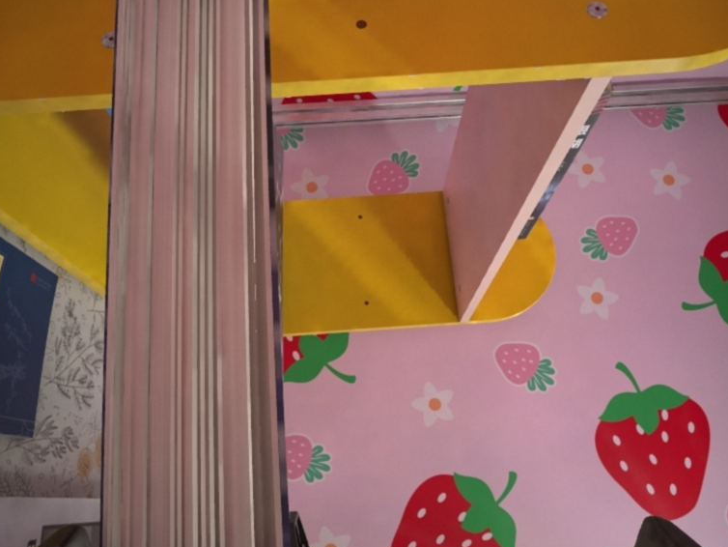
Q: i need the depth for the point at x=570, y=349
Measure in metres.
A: 0.888 m
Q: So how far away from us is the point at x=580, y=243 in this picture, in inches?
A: 36.3 in
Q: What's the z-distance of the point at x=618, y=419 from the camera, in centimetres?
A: 86.7 cm
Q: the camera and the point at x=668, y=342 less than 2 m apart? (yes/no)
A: yes
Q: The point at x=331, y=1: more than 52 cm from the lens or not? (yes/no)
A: no
